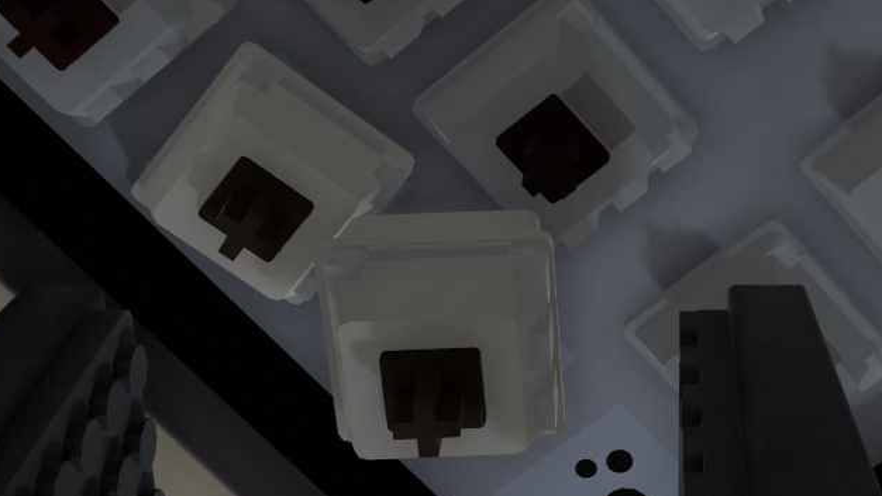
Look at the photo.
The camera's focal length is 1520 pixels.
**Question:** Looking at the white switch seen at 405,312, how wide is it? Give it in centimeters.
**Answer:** Probably around 1.5 cm.

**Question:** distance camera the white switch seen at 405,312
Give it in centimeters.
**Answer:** About 9.3 cm from the camera.

